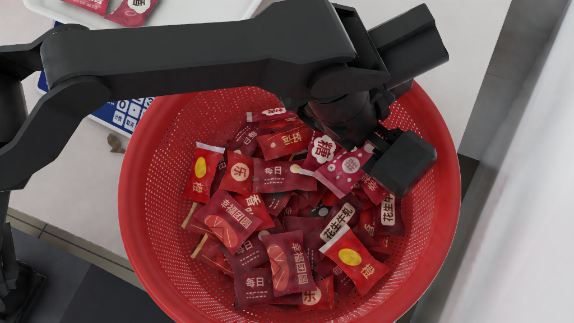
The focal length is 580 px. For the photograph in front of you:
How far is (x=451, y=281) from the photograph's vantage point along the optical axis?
740 mm

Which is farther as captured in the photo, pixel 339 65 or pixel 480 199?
pixel 480 199

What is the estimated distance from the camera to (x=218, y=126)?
754 millimetres

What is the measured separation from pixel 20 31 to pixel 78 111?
565 mm

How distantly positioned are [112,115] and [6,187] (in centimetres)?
37.1

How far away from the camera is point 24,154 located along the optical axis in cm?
38.6

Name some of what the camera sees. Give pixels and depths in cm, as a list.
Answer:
- red sweet packet [201, 185]: 70.8 cm
- dark red packet [291, 255]: 65.9 cm

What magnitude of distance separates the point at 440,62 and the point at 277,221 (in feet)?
0.912

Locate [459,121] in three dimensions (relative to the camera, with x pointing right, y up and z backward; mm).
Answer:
(222, 51, -747)

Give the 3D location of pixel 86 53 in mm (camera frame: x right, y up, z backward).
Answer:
(-130, 70, -379)

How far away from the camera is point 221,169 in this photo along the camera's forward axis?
28.23 inches

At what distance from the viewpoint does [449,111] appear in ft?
2.475

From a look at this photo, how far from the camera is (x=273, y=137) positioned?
71.6cm

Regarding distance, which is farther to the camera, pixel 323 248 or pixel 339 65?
pixel 323 248

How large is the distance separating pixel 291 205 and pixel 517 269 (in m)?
0.389

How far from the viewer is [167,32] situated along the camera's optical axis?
410 mm

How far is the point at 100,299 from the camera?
782mm

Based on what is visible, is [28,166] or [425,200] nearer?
[28,166]
